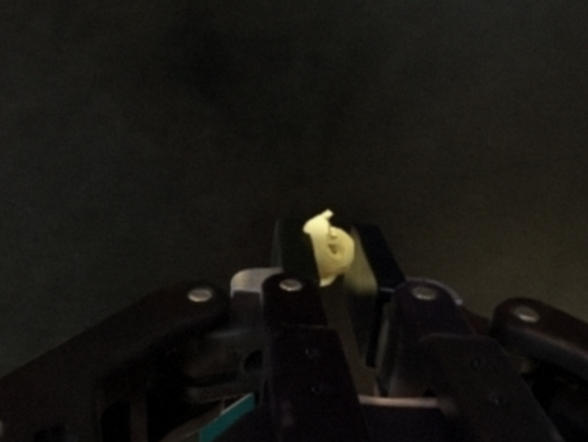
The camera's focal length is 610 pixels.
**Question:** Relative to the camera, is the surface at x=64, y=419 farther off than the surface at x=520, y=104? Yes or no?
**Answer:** no

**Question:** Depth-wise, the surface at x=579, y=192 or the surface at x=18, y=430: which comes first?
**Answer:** It looks like the surface at x=18, y=430 is nearer.

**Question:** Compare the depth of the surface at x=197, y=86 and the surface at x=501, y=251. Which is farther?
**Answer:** The more distant is the surface at x=501, y=251.

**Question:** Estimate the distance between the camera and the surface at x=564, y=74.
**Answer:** I'd say 0.187 m.

